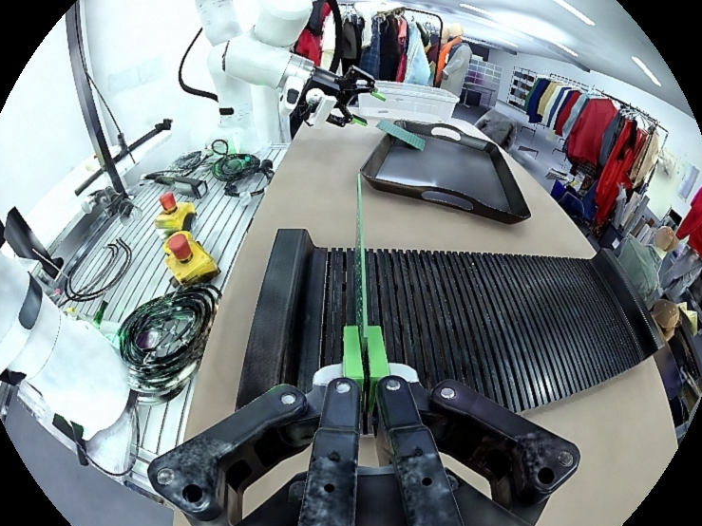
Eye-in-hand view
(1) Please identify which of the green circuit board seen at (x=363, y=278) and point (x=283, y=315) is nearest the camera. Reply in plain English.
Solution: The green circuit board seen at (x=363, y=278), by the look of it.
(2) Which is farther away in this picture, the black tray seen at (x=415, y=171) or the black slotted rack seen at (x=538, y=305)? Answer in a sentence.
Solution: It's the black tray.
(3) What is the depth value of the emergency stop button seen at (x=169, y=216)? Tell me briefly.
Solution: About 47.0 cm from the camera.
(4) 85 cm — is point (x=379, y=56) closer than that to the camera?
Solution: no
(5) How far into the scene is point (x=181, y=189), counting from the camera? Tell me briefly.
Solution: Looks like 62.7 cm.
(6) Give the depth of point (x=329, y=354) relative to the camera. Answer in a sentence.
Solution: It's about 18.7 cm away.
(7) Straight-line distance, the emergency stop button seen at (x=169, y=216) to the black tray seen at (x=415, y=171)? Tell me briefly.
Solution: Roughly 52.3 cm in a straight line.
